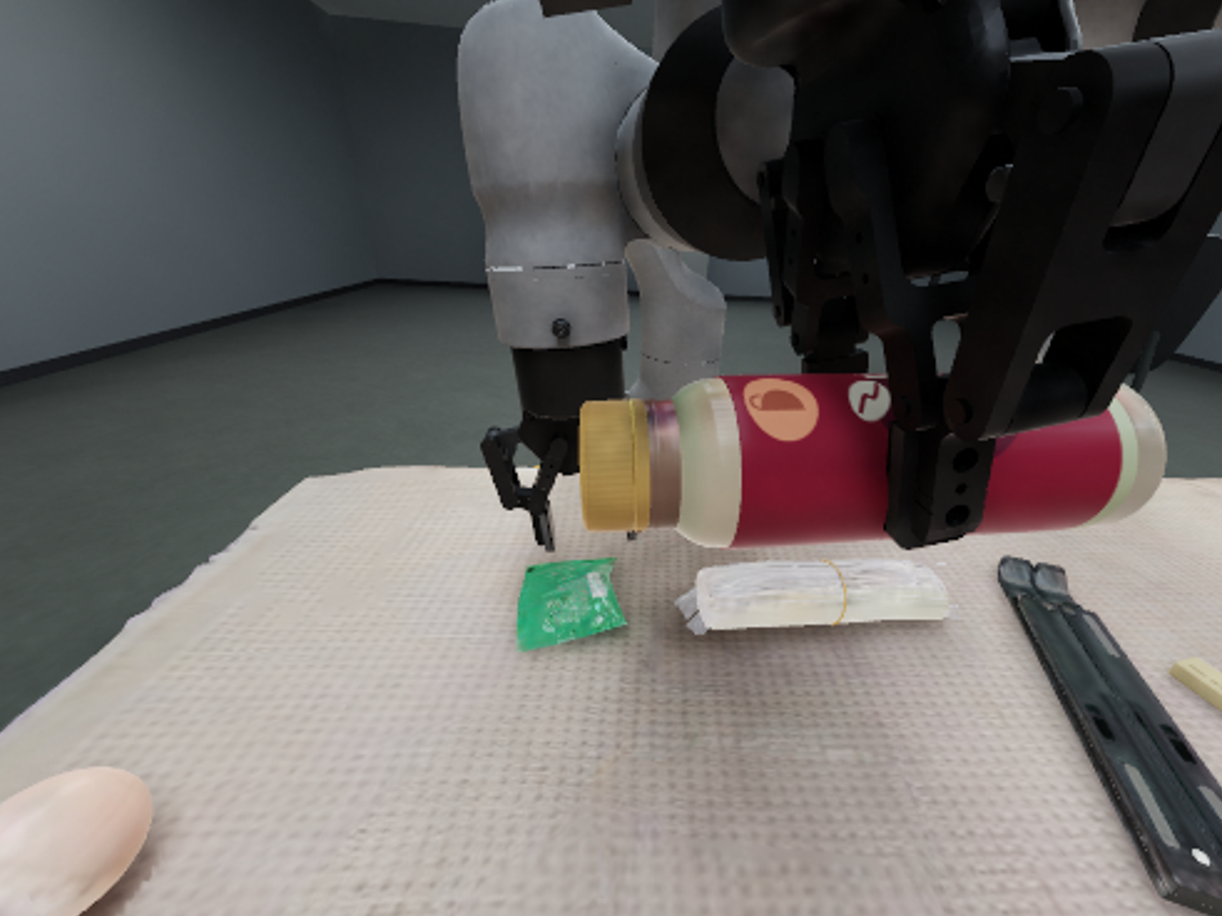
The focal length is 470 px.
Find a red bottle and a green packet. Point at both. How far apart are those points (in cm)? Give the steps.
Red bottle: pixel (722, 489), depth ≈ 12.0 cm
Green packet: pixel (561, 603), depth ≈ 38.8 cm
Gap across the image ≈ 16.4 cm
Depth gap = 38.8 − 12.0 = 26.8 cm
Straight-line distance = √(gap across the image² + depth gap²) = √(16.4² + 26.8²) = 31.4 cm
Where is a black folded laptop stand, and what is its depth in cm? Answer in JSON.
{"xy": [1161, 787], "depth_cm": 27.9}
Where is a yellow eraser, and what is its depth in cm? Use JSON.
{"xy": [1200, 683], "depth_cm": 35.7}
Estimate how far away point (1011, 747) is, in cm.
31.5
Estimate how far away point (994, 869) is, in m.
0.253
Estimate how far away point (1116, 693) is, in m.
0.337
